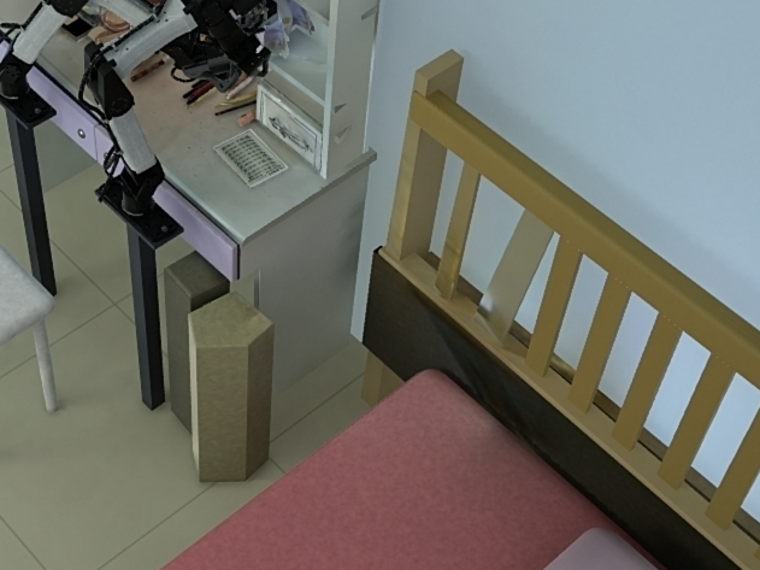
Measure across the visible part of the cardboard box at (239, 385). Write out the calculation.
Physical size: about 18.7 cm
Edges: (190, 387), (272, 385)
Size in the image = sqrt((272 - 190)^2 + (387 - 385)^2) = 82 px
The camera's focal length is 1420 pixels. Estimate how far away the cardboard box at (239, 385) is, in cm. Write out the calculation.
Depth = focal length * physical size / size in the image = 1420 * 18.7 / 82 = 323.8 cm
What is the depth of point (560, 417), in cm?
296.4
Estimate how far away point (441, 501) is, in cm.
297.8
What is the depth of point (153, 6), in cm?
297.8
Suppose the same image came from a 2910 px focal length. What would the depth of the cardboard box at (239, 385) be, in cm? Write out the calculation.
Depth = focal length * physical size / size in the image = 2910 * 18.7 / 82 = 663.6 cm
